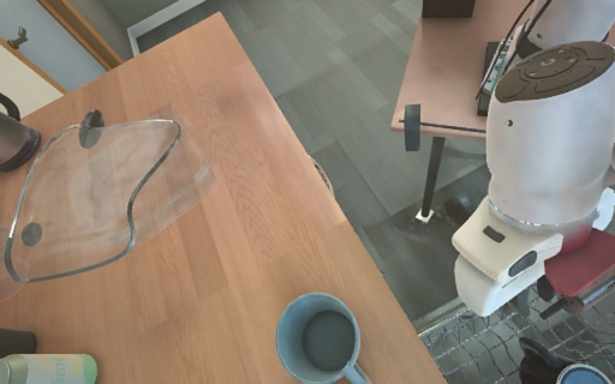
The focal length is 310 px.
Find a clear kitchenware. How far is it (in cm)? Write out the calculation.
Location: (94, 177)
Opposite edges: (49, 279), (117, 124)
Size in pixels = √((117 − 49)² + (279 − 124)²) = 169 px
Physical size ≈ 28.4 cm
Distance = focal length × physical size ÷ size in pixels = 310 × 28.4 ÷ 169 = 52.1 cm
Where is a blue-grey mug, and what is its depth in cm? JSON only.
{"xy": [315, 358], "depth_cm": 38.8}
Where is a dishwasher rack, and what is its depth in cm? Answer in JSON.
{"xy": [465, 311], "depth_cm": 49.2}
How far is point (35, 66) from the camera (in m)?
1.177
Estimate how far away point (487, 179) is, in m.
1.379
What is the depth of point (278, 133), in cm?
58.1
